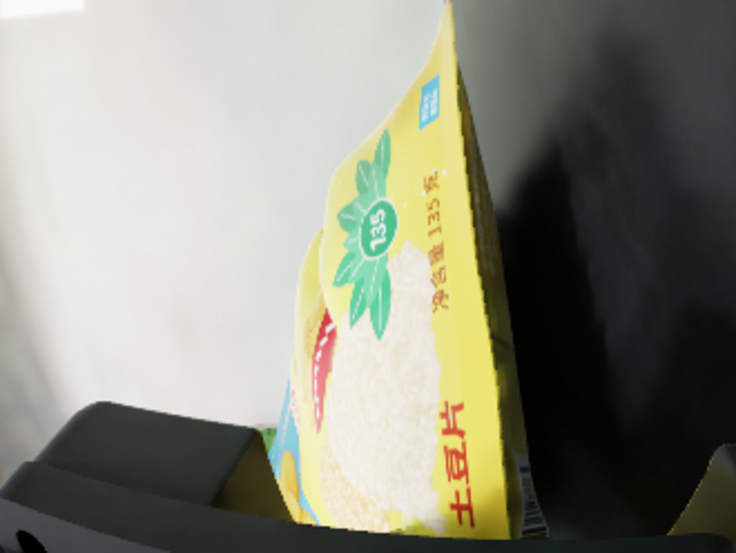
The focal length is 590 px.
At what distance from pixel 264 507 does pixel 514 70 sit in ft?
0.626

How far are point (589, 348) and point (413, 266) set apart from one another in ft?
0.186

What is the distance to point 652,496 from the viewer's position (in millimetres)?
132

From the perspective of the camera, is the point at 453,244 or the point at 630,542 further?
the point at 453,244

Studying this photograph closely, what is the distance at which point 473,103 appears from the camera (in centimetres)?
25.4

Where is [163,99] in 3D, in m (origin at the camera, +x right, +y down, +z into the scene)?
(-0.115, -0.094, 0.305)

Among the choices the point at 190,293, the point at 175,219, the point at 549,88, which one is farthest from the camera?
the point at 190,293

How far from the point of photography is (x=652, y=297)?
12.9 centimetres

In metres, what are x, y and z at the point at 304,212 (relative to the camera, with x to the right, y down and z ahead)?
(-0.039, -0.038, 0.359)

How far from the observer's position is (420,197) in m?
0.167

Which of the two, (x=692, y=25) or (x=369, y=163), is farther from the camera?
(x=369, y=163)

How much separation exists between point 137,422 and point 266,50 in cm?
28.1

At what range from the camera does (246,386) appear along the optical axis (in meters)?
0.438

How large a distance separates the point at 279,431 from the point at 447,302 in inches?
12.10

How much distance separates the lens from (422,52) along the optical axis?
308 millimetres

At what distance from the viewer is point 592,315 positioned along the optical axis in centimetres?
16.0

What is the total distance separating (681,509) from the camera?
0.119 m
